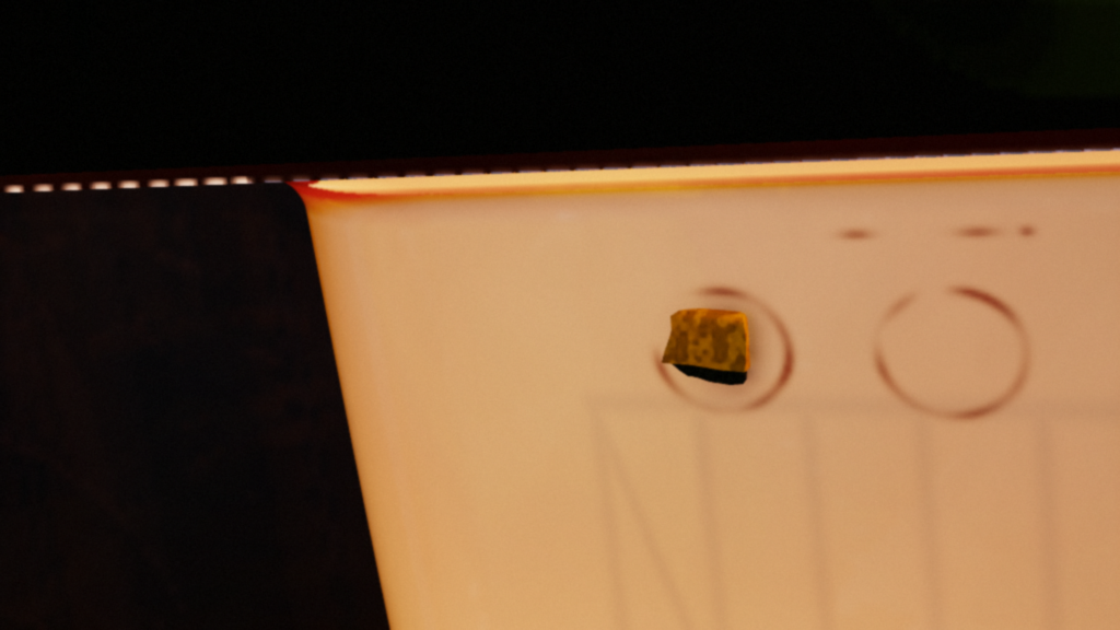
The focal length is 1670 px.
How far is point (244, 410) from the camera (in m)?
0.91
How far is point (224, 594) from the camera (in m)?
0.95
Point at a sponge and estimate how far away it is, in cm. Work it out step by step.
Location: (706, 334)
Edges: (703, 379), (715, 309)
Size in the image = √((715 - 703)² + (379 - 309)²) = 71 px
Actual size ≈ 1.5 cm
Distance from the camera = focal length × actual size / size in the image = 1670 × 1.5 / 71 = 35.3 cm
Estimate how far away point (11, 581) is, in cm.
101.9
